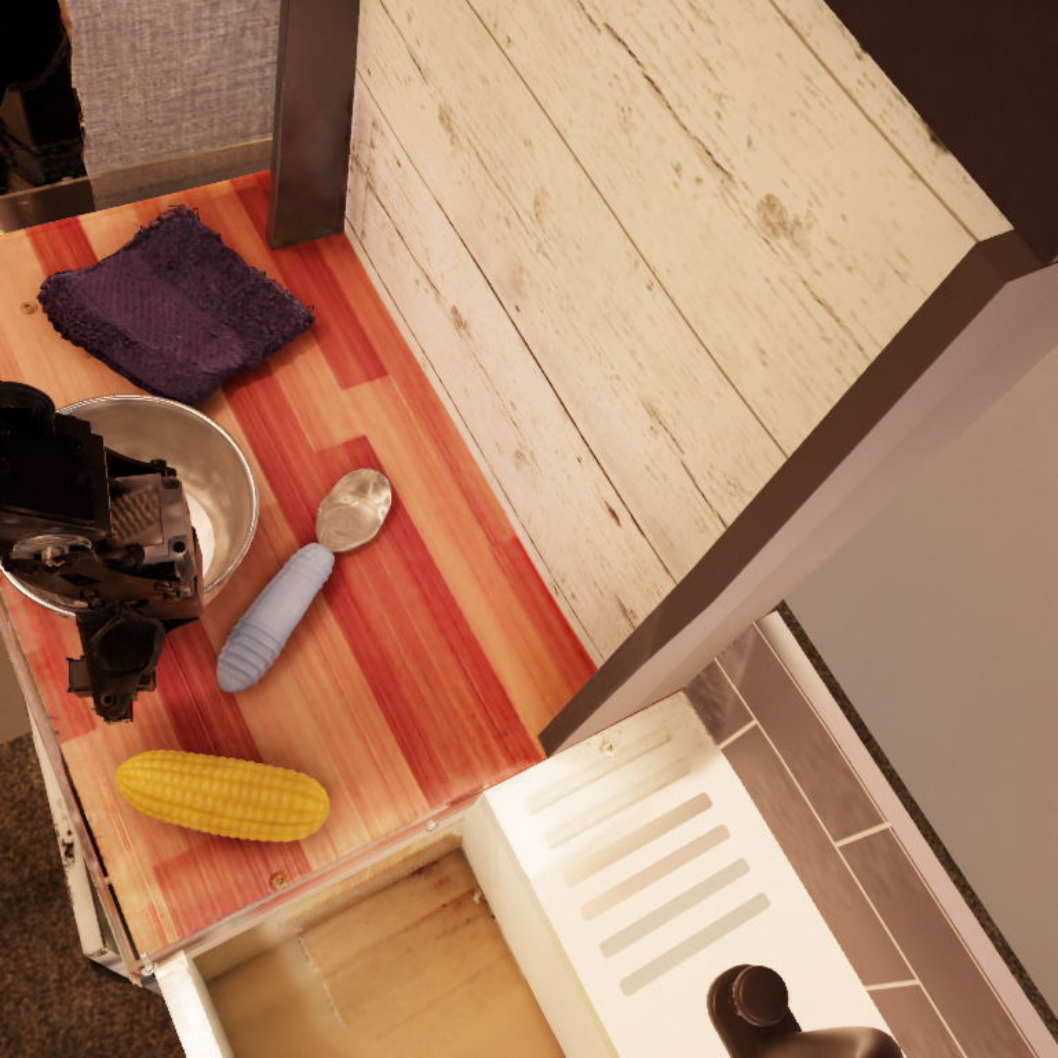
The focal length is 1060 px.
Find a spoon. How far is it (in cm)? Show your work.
Position in the image: (266, 635)
Opposite edges: (217, 682), (383, 475)
Span in pixels = sqrt((383 - 217)**2 + (682 - 475)**2) = 265 px
True span ~ 13.5 cm
Depth = focal length * true span / span in pixels = 1060 * 13.5 / 265 = 54.0 cm
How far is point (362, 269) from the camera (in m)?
0.62
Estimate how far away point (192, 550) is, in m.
0.36
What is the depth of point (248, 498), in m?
0.50
